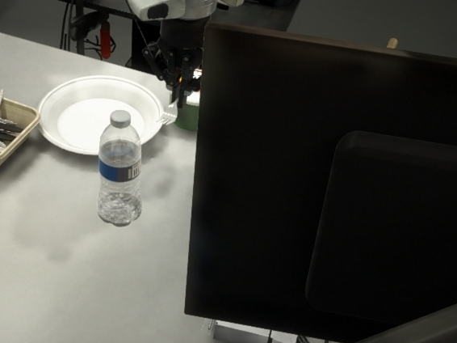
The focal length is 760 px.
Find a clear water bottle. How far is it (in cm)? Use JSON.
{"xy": [116, 179], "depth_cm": 111.5}
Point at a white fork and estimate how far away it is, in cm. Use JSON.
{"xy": [172, 113], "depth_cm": 122.8}
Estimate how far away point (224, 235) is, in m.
0.79
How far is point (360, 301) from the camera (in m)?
0.78
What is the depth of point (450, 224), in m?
0.70
